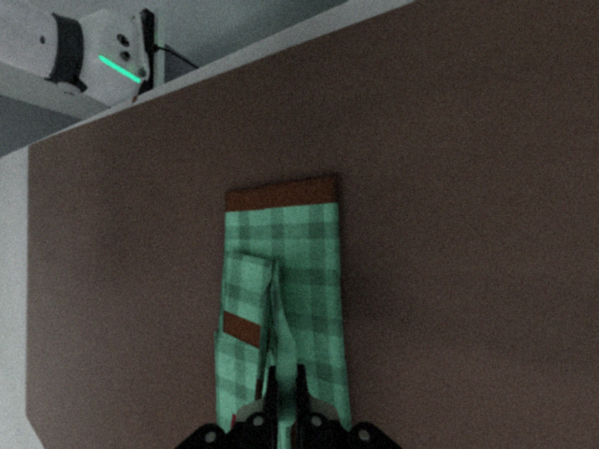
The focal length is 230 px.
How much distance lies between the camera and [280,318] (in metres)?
0.143

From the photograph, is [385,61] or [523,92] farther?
[385,61]

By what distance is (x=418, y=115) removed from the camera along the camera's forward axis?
0.548ft

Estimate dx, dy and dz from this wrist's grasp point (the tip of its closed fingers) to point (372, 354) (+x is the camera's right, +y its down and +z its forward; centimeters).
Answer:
(6.3, 0.5, 4.1)

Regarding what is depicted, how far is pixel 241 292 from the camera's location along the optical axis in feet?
0.739

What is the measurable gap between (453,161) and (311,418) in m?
0.167

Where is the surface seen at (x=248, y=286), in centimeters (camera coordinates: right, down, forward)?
(-5.0, 6.1, 22.2)

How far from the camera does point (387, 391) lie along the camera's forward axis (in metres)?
0.177

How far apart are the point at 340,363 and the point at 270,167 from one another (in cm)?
18.2

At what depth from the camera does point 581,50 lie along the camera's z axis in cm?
13.2

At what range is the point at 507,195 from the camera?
14.6cm

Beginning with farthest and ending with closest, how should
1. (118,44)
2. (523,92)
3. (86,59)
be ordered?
(118,44)
(86,59)
(523,92)

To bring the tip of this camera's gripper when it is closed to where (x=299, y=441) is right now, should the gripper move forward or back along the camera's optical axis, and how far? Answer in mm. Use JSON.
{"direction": "back", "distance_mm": 37}

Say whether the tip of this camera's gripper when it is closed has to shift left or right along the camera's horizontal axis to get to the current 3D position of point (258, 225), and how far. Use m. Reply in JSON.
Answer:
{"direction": "left", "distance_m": 0.033}

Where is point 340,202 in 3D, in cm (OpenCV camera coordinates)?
(3.3, -1.8, 19.3)

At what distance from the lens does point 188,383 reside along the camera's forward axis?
0.285m

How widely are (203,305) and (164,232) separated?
0.387 feet

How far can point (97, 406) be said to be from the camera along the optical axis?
408mm

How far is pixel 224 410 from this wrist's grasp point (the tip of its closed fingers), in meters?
0.163

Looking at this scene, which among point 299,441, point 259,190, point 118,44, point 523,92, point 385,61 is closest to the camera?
point 299,441

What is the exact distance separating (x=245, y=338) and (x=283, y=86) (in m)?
0.245

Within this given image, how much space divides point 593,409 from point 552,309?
0.171 ft

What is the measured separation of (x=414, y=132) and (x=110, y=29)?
65.2cm

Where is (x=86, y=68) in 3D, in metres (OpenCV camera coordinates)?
(-0.423, -0.308, 0.433)

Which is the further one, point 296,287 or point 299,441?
point 296,287

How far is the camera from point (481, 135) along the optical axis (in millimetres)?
151

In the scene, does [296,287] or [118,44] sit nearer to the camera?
[296,287]
